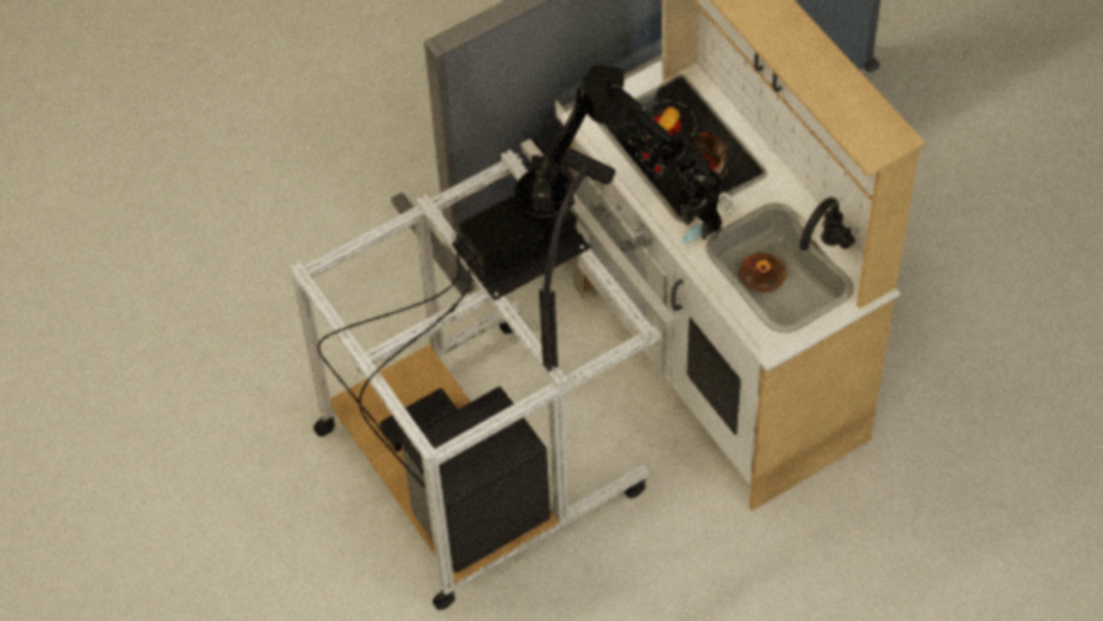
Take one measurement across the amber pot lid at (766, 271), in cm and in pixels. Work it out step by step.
Real size ≈ 8.1 cm
Edges: (739, 271), (785, 271)
Apparent size = 785 - 739 = 46 px
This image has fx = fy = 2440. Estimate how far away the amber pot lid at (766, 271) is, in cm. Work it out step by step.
Distance = focal length × real size / apparent size = 2440 × 8.1 / 46 = 429.7 cm
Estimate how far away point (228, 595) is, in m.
4.55
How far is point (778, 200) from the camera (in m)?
4.36
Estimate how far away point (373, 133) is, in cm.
512.7
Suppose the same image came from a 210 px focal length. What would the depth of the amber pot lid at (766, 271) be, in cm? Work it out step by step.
Distance = focal length × real size / apparent size = 210 × 8.1 / 46 = 37.0 cm
